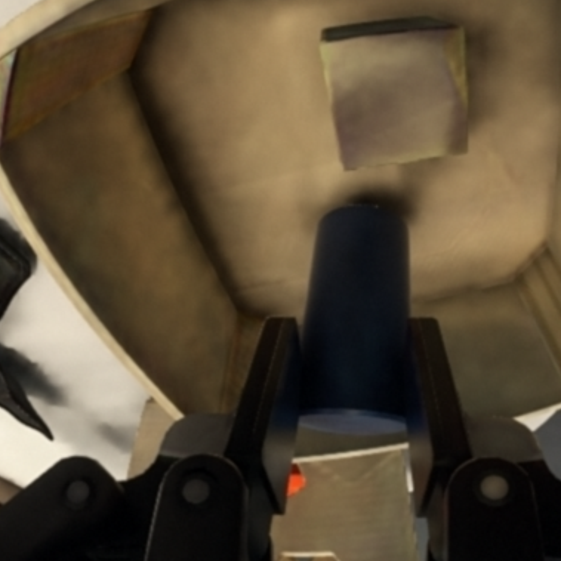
### Which one is more distant from the lens: pixel (523, 284) or the blue cylinder @ (350, 342)?
pixel (523, 284)

### How far from the camera would you say pixel (298, 318) is, in cm?
15.6

### Depth of the block @ (415, 107) from the viewer, in cm?
7.1

### how much further back is pixel (28, 327) compared to pixel (367, 130)
Report lengths in cm.
11.4

### What's the distance to pixel (397, 99) from the camera position, in cm?
7.1

### which one closer to camera, pixel (9, 419) or pixel (98, 206)?
pixel (98, 206)

